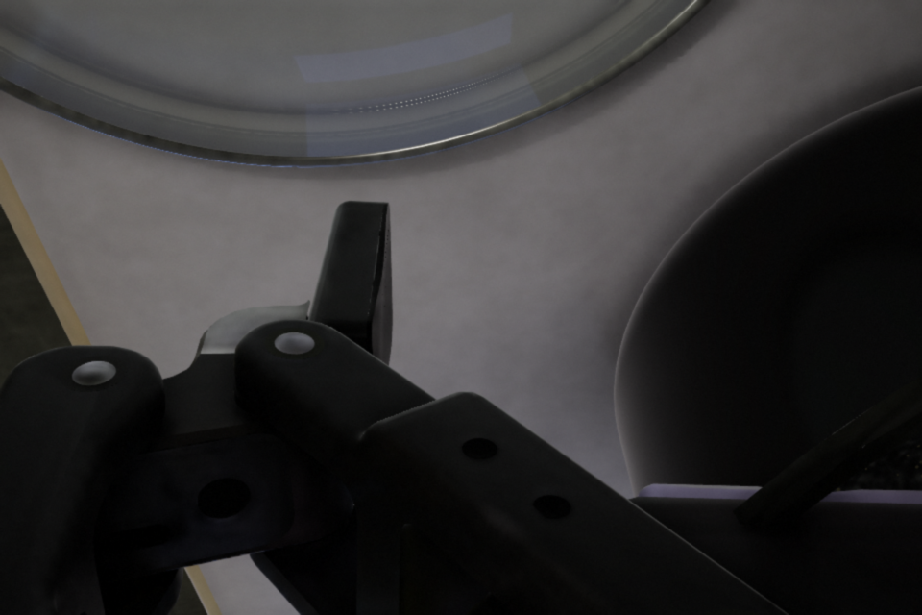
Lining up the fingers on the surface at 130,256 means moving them 13.2 cm to the left and 7.6 cm down.
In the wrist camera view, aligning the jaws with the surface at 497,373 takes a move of 2.3 cm to the left and 13.8 cm down.
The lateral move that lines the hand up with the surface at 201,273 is 11.3 cm to the left.
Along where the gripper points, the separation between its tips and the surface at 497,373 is 18.5 cm.
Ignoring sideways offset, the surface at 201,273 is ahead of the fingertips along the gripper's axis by 15.7 cm.
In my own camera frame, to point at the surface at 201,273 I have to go down.
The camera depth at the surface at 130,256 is 34.2 cm.
